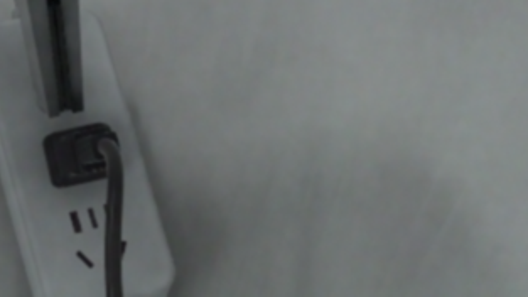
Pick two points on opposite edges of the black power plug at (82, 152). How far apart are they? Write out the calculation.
Physical span ≈ 2.0 cm
Edges: (77, 126), (88, 181)
Span in the image = √((88 - 77)² + (181 - 126)²) = 56 px
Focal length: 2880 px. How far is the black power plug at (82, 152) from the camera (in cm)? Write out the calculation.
Distance from the camera = focal length · physical span / span in the image = 2880 · 2.0 / 56 = 102.9 cm
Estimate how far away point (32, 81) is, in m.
1.055
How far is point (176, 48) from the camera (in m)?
1.113
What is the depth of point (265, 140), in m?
1.101
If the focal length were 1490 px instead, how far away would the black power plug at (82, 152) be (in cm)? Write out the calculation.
Distance from the camera = focal length · physical span / span in the image = 1490 · 2.0 / 56 = 53.2 cm
